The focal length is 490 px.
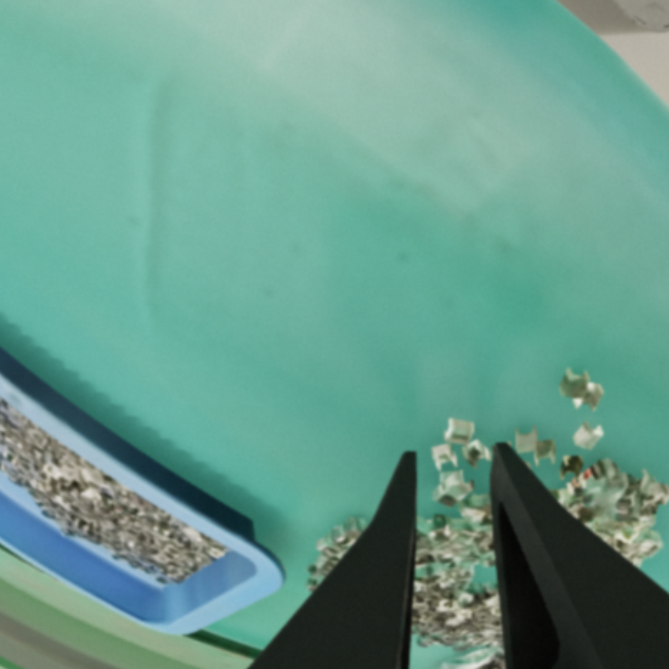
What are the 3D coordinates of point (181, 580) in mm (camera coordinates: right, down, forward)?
(-71, 104, 187)

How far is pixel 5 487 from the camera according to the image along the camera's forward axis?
0.178 metres

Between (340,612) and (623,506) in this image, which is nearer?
(340,612)

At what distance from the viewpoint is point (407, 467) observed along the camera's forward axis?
4.16 inches

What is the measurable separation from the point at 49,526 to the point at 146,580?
0.176 feet

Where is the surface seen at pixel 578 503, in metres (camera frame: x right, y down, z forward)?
(0.076, 0.052, 0.131)

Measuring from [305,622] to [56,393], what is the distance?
4.76 inches

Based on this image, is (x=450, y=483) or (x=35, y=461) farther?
(x=35, y=461)

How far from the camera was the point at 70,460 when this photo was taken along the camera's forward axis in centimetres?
14.8

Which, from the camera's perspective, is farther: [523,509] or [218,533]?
[218,533]

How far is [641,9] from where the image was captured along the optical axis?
15.53 inches

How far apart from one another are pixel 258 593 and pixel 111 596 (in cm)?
8.9

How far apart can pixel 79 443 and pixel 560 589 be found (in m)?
0.126

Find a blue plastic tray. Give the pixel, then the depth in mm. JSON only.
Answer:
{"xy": [35, 535], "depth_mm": 181}

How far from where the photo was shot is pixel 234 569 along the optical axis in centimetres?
16.0

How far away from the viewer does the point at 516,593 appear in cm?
9.1

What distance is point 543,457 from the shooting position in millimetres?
129

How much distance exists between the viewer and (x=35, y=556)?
0.582 feet
